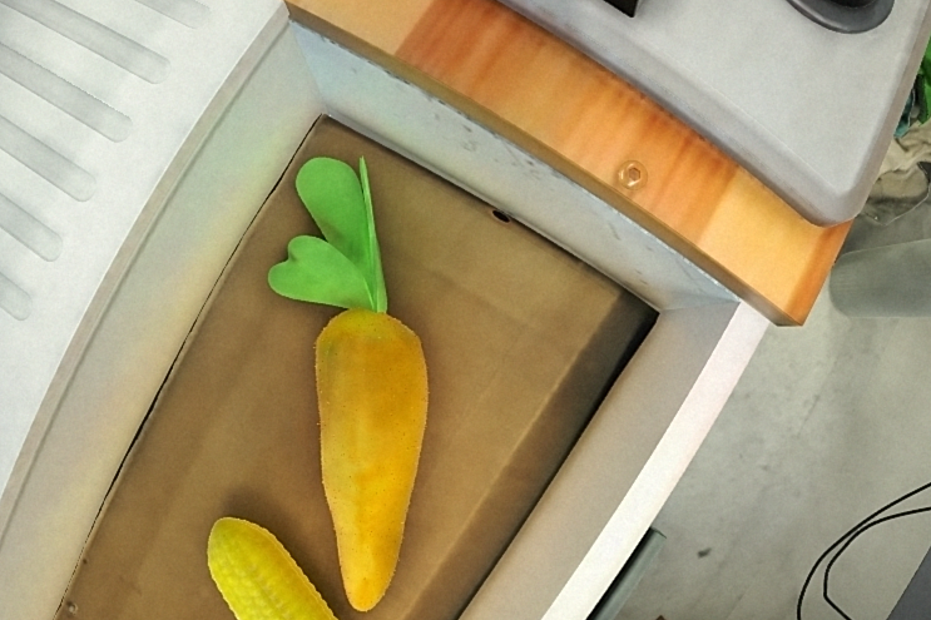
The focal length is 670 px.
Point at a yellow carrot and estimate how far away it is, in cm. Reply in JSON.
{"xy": [389, 406], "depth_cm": 21.3}
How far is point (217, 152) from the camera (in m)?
0.180
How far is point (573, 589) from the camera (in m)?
0.175
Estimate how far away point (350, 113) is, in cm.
23.4
